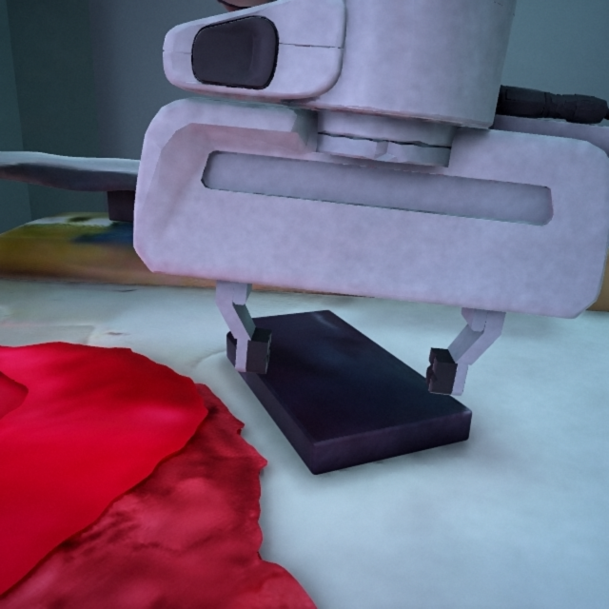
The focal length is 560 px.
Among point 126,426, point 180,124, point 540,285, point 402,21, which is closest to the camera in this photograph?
point 402,21

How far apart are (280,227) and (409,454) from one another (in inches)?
5.65

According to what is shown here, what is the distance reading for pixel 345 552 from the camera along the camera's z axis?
0.228 metres

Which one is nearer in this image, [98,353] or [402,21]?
[402,21]

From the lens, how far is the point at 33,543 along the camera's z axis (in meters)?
0.210

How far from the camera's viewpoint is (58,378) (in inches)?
13.80

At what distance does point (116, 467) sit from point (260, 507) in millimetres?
68

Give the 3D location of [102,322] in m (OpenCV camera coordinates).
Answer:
(-0.169, 0.015, 0.471)

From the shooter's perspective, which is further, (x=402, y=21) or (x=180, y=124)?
(x=180, y=124)

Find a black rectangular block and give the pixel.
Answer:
(326,406)

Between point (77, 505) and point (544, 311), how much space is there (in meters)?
0.212

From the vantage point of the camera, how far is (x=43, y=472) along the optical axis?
0.830 feet

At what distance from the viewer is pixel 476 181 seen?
228 millimetres

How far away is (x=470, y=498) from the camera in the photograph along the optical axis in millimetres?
264

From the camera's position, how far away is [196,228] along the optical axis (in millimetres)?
235

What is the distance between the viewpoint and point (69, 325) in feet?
1.510

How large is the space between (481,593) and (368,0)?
0.214 m

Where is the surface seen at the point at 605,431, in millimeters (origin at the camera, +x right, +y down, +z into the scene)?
(175, 74, 327)
